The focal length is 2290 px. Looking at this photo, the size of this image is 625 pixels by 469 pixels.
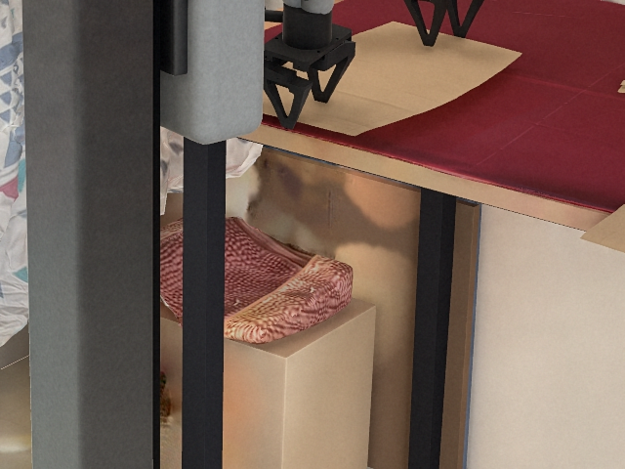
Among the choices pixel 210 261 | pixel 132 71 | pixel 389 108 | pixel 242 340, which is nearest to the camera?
pixel 132 71

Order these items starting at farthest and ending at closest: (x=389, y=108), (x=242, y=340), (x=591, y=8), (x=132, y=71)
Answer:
(x=242, y=340), (x=591, y=8), (x=389, y=108), (x=132, y=71)

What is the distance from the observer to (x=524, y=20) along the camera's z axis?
3.160 metres

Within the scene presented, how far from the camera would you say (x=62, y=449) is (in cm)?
251.8

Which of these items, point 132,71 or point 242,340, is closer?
point 132,71

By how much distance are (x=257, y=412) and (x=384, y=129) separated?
0.879 meters

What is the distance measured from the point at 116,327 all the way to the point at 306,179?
1214 mm

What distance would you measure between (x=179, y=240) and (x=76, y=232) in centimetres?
123.4

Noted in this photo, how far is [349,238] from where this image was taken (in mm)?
3633

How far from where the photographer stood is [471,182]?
2.580 meters

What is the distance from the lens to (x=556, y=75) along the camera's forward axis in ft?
9.620

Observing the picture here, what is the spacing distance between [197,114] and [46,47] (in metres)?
0.177

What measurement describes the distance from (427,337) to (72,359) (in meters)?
1.175

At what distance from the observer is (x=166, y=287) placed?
355.8 centimetres

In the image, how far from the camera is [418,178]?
8.603 feet

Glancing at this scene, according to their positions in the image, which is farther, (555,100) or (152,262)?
(555,100)

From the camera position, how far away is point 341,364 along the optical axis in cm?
356.7

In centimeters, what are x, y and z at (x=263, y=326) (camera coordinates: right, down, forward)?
(-7.4, 13.8, 343.0)

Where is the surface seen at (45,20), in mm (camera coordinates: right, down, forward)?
(-274, -220, 2350)

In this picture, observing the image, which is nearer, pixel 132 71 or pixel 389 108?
pixel 132 71

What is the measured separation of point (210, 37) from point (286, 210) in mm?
1316

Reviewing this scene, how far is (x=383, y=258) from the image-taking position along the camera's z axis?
11.825 feet

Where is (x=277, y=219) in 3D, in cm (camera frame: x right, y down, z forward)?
(-5.6, -2.4, 370.6)
